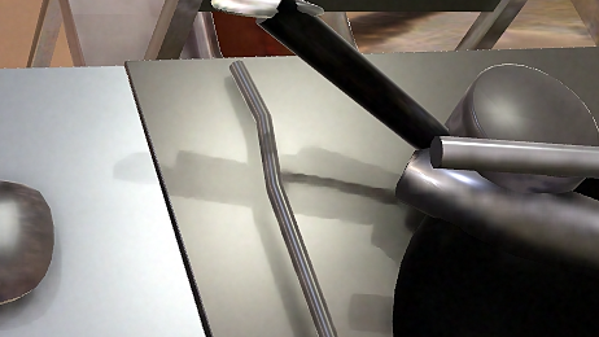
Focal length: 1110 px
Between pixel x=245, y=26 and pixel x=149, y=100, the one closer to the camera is pixel x=149, y=100.
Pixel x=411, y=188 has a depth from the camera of 98cm.
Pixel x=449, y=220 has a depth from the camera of 99cm.
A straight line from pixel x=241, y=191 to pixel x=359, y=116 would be 17cm long.
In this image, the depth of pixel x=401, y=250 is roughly 99cm.
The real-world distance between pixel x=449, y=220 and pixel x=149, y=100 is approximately 29cm.
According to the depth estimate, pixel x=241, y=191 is 97cm from the camera.
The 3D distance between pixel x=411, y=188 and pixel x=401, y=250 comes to 6cm.
